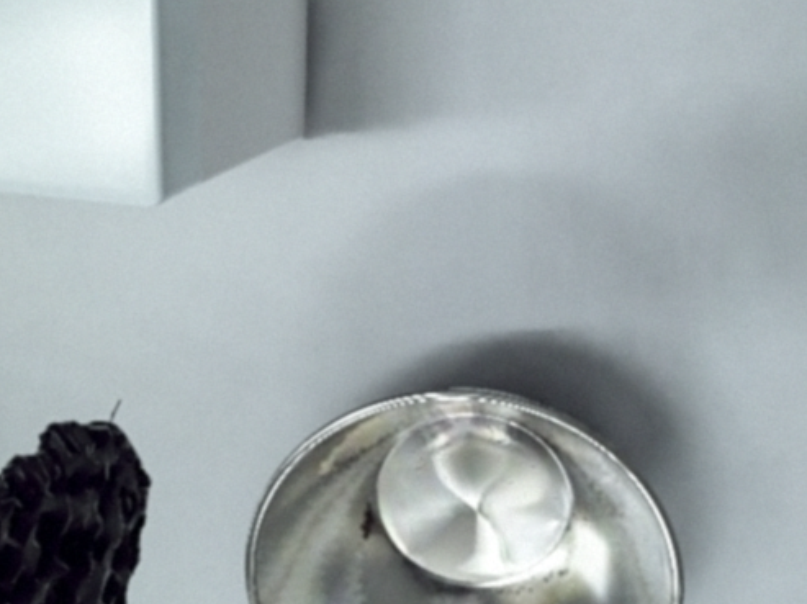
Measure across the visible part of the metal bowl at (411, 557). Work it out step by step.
True size ≈ 17.3 cm
Opposite edges: (245, 575), (684, 575)
Size in pixels = 684 − 245 = 439 px
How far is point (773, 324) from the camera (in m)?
0.329
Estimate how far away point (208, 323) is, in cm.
34.3
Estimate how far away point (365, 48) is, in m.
0.307
